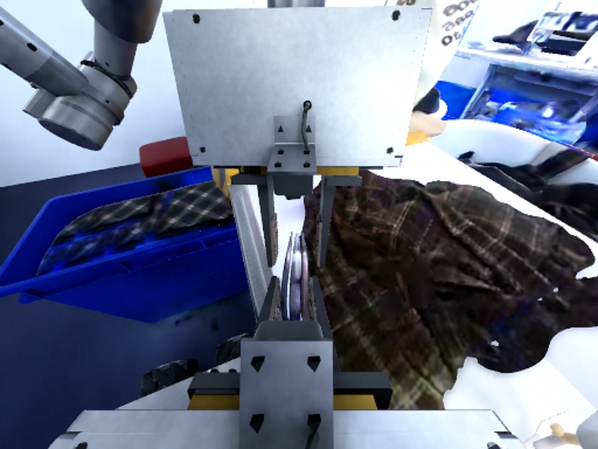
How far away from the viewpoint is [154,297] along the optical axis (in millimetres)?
773

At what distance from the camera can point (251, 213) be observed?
36.3 centimetres

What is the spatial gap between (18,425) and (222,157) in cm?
142.3

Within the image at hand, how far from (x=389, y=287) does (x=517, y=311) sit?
0.15 metres

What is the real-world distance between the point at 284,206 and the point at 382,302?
0.764 feet

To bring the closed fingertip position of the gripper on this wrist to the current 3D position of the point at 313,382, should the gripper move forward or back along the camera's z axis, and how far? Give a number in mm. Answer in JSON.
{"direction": "back", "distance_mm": 105}

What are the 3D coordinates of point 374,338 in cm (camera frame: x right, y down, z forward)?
(8.6, 13.1, 21.7)

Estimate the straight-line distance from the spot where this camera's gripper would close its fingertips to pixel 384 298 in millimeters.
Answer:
151

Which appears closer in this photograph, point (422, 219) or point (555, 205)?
point (422, 219)

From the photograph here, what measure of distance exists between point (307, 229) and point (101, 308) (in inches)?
34.57

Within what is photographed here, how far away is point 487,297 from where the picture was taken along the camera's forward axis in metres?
0.25

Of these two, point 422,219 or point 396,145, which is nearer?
point 396,145

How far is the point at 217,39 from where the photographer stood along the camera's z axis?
109 millimetres

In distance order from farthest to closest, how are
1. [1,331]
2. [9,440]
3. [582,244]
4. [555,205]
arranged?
[1,331]
[9,440]
[555,205]
[582,244]

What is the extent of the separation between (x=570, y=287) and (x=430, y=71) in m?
0.50

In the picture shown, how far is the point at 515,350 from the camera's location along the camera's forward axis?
0.21 meters

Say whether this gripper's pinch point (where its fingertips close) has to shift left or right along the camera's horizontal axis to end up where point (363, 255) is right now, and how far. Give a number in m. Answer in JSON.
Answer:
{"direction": "right", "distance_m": 0.103}

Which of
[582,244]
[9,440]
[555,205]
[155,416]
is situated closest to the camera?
[155,416]

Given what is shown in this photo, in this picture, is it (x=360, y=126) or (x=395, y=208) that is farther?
(x=395, y=208)

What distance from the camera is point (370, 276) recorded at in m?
0.27

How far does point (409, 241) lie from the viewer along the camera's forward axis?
0.29 meters

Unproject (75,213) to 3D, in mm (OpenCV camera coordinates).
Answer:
(-884, -44, 747)

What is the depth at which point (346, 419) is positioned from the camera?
0.213 ft

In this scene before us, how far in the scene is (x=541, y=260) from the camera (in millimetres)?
279

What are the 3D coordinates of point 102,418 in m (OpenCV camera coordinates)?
(-0.068, 0.067, 0.065)

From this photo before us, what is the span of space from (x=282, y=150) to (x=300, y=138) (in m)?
0.02

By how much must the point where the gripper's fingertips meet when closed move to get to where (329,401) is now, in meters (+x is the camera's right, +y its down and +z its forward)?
(0.013, -0.003, -0.105)
